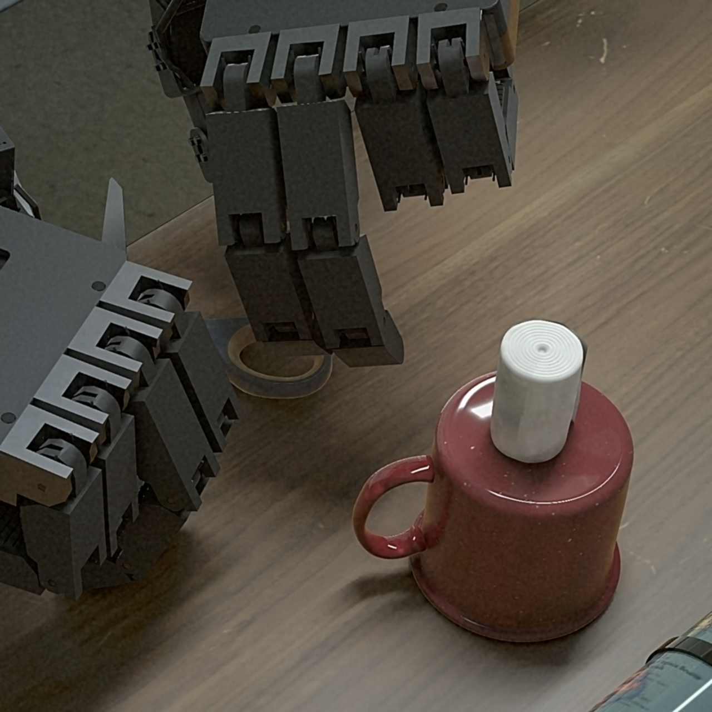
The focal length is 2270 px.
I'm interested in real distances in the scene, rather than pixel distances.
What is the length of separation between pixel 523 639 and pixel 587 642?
28 mm

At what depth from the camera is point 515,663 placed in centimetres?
94.1

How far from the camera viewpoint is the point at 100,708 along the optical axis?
914 millimetres

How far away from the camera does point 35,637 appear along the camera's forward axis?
3.071 ft

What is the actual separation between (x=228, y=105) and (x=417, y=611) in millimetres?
227

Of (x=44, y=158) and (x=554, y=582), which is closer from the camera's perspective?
(x=554, y=582)

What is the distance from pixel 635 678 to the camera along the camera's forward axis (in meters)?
0.876

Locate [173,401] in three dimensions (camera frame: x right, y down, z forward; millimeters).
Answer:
(-71, 18, 876)

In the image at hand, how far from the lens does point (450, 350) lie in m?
1.062

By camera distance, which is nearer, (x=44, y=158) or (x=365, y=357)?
(x=365, y=357)

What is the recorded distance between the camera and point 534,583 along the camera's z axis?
0.925 metres

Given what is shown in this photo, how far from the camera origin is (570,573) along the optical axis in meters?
0.926

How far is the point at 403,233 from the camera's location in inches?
43.89

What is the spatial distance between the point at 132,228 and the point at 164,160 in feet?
0.366

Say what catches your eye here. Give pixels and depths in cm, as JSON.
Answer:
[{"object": "small white cylinder", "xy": [523, 427], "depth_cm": 89.4}, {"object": "red cup", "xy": [552, 542], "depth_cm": 90.6}]

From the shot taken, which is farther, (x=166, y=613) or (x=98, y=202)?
(x=98, y=202)

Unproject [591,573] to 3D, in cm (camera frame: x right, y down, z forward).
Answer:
(9.7, 9.0, 93.7)

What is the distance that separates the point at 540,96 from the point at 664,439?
24.1 cm
